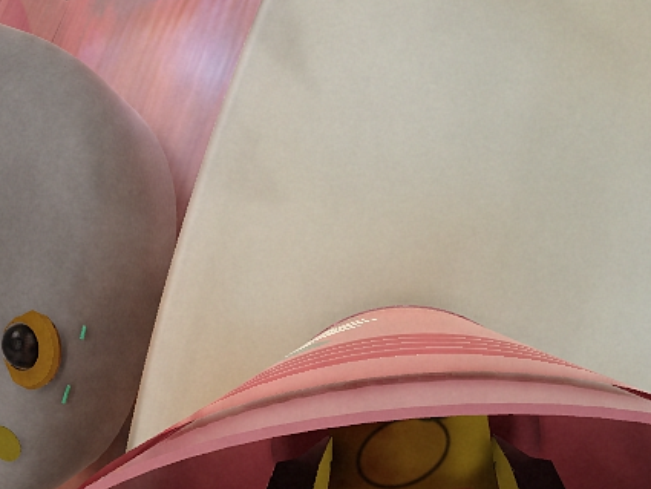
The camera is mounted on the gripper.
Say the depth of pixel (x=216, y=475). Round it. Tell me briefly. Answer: The distance from the camera to pixel (x=216, y=475) is 17 centimetres.
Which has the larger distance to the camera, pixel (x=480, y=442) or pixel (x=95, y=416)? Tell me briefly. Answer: Looking at pixel (x=480, y=442) and pixel (x=95, y=416), the one further back is pixel (x=95, y=416).
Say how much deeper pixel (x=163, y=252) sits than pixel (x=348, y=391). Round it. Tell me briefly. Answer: The camera's distance to pixel (x=163, y=252) is greater than its distance to pixel (x=348, y=391) by 55 centimetres.
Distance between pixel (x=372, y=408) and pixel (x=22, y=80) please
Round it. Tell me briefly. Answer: Pixel (x=372, y=408) and pixel (x=22, y=80) are 56 centimetres apart.
